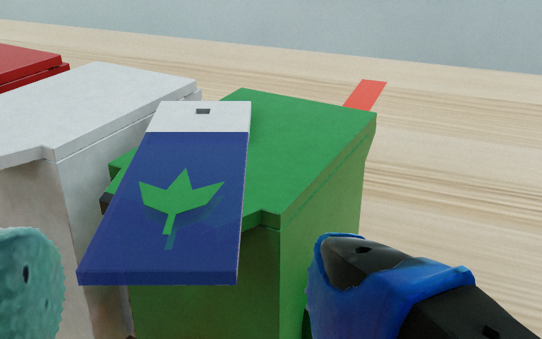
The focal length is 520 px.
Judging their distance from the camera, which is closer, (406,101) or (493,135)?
(493,135)

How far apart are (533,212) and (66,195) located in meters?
0.207

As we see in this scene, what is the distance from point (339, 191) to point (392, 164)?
160mm

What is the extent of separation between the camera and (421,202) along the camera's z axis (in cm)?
25.4

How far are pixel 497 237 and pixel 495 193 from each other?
40 millimetres

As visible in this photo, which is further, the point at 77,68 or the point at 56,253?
the point at 77,68

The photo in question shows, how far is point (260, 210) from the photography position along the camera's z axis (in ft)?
0.349

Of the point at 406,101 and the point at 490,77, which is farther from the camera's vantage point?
the point at 490,77

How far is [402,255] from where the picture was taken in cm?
6.9

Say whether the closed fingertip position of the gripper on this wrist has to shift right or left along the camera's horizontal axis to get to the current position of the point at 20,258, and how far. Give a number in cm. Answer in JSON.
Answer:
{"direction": "left", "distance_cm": 2.2}

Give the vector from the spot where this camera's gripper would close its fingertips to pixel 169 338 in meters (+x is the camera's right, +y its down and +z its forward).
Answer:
(-0.013, 0.032, 0.046)

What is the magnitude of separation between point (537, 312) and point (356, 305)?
15.1 centimetres

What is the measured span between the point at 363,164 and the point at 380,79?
0.282 metres

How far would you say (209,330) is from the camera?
0.132 metres

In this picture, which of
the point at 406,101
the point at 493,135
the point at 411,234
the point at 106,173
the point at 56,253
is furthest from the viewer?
the point at 406,101

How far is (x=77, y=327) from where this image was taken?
6.44 inches

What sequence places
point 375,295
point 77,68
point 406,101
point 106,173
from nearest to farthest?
1. point 375,295
2. point 106,173
3. point 77,68
4. point 406,101

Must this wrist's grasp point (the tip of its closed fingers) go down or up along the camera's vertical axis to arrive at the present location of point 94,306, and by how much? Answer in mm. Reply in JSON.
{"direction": "down", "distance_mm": 28}

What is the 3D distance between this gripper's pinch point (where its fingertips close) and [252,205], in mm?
16

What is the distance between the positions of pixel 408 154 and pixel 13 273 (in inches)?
10.03

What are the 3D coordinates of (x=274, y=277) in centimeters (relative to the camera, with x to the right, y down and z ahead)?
(0.1, 2.3, 11.3)

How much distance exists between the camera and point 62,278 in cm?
8.9

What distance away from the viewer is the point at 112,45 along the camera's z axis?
1.663 ft

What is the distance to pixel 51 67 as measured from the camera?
0.662 feet

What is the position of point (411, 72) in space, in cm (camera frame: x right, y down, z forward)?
(11.6, -8.0, 43.3)

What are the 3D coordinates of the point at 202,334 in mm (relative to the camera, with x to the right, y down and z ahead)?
(-17, 42, 134)

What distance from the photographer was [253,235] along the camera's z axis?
110 mm
